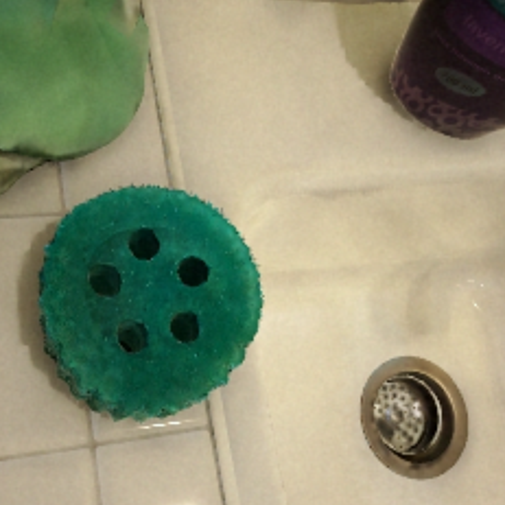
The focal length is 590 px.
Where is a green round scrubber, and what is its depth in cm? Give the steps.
Location: (189, 278)
Endpoints: (131, 183), (169, 415)
Size in the image = √((169 − 131)² + (415 − 183)²) = 235 px
Real size ≈ 10.0 cm
Depth = focal length × real size / size in the image = 590 × 10.0 / 235 = 25.1 cm
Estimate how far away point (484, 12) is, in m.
0.278
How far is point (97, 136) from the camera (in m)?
0.297
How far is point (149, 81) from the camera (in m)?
0.318
